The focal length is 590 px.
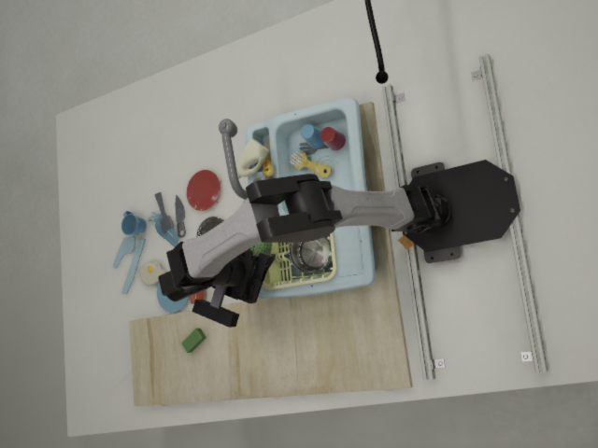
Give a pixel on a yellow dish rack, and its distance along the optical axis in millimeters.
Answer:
(276, 278), 1266 millimeters

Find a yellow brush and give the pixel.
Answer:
(303,160)

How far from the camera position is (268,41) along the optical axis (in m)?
1.457

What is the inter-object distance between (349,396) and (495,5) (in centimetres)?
86.3

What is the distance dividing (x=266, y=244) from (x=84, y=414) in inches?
31.14

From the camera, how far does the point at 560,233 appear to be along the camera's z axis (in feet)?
3.563

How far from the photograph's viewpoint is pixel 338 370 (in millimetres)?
1247

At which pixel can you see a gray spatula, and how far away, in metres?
(164, 227), 1.531 metres

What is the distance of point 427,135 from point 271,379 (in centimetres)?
63.5

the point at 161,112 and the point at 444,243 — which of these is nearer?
the point at 444,243

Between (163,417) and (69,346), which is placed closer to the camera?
(163,417)

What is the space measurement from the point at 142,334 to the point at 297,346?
0.455m

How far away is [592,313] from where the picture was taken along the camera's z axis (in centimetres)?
104.4

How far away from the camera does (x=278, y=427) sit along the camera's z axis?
6.988 feet

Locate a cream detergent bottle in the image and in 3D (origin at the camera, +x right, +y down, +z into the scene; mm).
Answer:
(252,152), at (-101, -156, 1283)

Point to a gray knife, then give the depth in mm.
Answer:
[180,217], 1516 mm

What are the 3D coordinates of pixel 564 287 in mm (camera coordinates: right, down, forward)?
(484, 117, 1071)

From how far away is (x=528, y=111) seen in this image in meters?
1.140

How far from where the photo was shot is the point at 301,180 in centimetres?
89.7

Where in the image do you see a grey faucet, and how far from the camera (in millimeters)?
(224, 126), 1110 millimeters

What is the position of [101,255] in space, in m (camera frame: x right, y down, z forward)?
(-0.551, 0.087, 1.638)

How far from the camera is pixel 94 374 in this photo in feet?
5.226

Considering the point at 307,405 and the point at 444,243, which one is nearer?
the point at 444,243
